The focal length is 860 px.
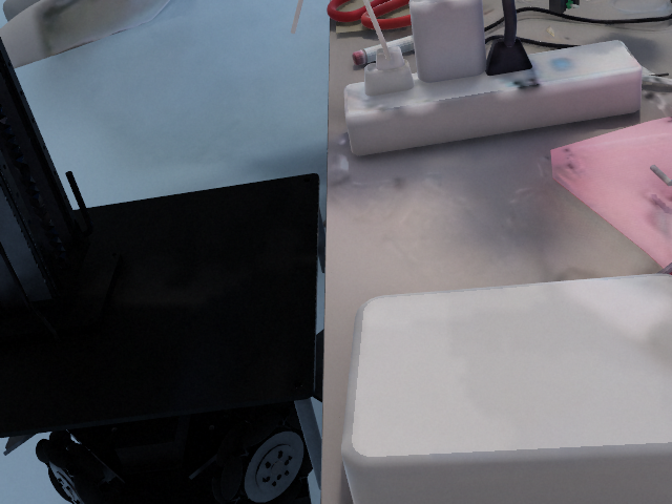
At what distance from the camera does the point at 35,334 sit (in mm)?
1152

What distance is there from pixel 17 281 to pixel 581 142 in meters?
0.823

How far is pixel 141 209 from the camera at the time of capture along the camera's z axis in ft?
4.581

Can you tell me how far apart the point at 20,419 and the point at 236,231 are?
41.5 cm

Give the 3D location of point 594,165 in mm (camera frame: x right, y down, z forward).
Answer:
(160, -53, 532)

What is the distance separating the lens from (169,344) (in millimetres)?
1104

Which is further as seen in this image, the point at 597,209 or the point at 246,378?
the point at 246,378

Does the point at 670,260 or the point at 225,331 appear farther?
the point at 225,331

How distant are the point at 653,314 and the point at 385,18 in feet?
1.611

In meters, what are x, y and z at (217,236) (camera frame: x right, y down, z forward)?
(-0.177, -0.023, 1.291)

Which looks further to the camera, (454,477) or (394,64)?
(394,64)

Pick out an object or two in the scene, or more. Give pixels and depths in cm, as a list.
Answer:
- small charger [397,75]: 58.3 cm
- power strip [557,98]: 56.7 cm
- black plug [505,58]: 58.0 cm

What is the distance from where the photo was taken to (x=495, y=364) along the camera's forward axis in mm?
353

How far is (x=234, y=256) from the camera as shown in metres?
1.240

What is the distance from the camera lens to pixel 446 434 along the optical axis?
0.328 m

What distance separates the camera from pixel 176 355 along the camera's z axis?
108.4cm

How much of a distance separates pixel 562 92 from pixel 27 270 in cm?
78.0

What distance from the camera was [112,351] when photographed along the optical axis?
1.113 metres
